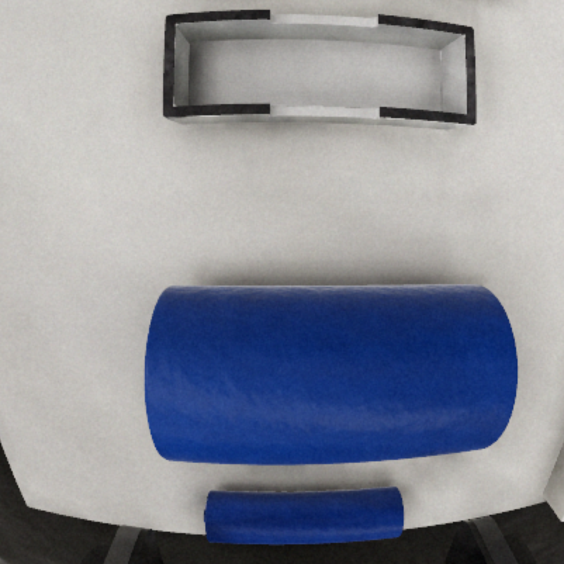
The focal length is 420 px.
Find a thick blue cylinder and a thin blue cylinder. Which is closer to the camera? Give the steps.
Thick blue cylinder: pixel (218, 348), depth ≈ 5.8 cm
Thin blue cylinder: pixel (304, 519), depth ≈ 8.7 cm
Depths: 5.8 < 8.7
Answer: thick blue cylinder
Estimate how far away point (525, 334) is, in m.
0.09
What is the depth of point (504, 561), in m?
0.06
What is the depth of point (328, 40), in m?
0.07
